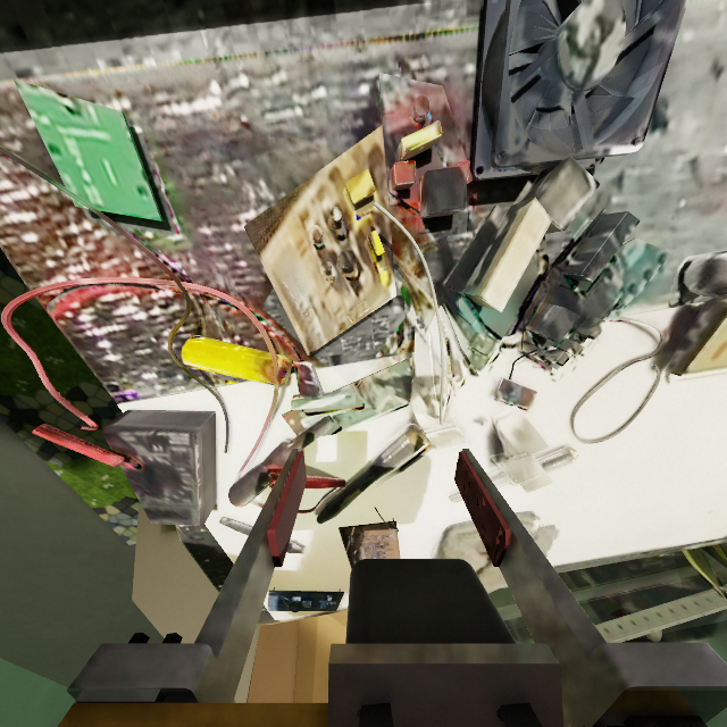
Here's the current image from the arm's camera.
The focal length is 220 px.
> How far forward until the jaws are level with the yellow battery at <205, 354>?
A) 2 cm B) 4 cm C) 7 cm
B
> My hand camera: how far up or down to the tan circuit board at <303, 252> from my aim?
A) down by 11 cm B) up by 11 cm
B
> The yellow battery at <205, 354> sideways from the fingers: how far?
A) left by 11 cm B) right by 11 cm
A
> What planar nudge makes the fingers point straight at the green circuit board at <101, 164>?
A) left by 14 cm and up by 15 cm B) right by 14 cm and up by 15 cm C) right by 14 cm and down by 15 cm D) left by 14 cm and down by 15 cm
A
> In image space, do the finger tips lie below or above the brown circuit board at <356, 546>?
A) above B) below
A
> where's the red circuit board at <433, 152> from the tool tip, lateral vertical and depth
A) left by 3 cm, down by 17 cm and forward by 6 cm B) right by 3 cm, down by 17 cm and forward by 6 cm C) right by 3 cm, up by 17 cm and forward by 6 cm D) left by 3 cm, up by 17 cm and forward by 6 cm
C
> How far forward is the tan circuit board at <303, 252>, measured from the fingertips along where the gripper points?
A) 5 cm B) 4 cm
A
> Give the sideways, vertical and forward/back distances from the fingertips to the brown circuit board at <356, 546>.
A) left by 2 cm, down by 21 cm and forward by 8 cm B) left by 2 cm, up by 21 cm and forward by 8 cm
A
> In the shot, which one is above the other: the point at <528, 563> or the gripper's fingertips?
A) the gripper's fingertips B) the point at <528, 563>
A
